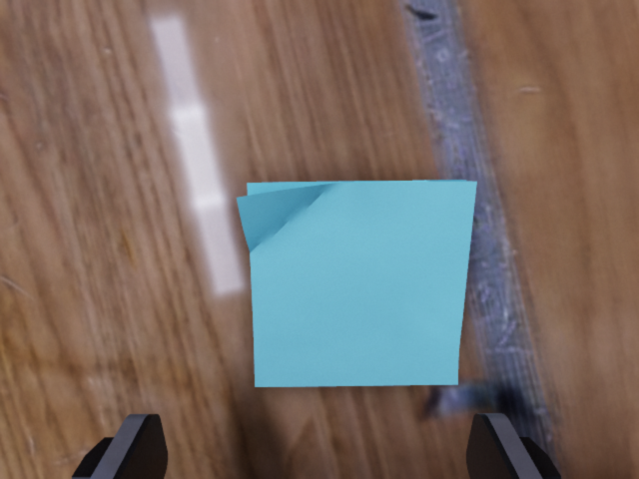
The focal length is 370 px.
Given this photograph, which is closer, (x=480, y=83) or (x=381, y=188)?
(x=381, y=188)

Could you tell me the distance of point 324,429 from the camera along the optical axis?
0.146 meters

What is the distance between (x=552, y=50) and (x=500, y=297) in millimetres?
96

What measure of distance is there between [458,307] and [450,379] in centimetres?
2.9

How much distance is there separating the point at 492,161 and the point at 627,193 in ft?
0.173

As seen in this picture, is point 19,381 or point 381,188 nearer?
point 381,188

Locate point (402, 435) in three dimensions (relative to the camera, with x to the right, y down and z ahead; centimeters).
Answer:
(3.3, 7.7, 14.6)

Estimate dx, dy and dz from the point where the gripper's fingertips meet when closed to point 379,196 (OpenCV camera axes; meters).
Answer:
(0.020, -0.067, 0.013)

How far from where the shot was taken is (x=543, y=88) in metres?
0.140

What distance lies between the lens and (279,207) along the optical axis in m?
0.121

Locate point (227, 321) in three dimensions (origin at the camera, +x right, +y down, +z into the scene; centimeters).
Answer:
(-3.6, 3.2, 14.5)

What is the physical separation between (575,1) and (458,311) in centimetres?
12.4

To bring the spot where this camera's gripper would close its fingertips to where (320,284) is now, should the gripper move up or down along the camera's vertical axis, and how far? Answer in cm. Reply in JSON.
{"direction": "up", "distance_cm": 3.6}

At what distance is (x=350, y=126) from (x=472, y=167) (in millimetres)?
49

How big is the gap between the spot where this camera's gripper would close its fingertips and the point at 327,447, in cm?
4.9

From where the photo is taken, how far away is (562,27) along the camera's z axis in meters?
0.139

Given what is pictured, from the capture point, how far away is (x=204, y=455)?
0.147 meters

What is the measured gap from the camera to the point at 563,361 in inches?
5.66

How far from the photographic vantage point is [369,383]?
0.139 metres

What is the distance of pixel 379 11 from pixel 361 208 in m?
0.078

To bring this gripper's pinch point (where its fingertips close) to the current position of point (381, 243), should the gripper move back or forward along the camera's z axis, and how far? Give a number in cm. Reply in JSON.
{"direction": "forward", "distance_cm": 1.9}

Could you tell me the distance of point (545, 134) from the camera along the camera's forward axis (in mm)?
141

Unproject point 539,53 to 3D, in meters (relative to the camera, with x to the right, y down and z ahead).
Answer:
(0.083, -0.070, 0.140)

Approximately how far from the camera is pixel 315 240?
130mm
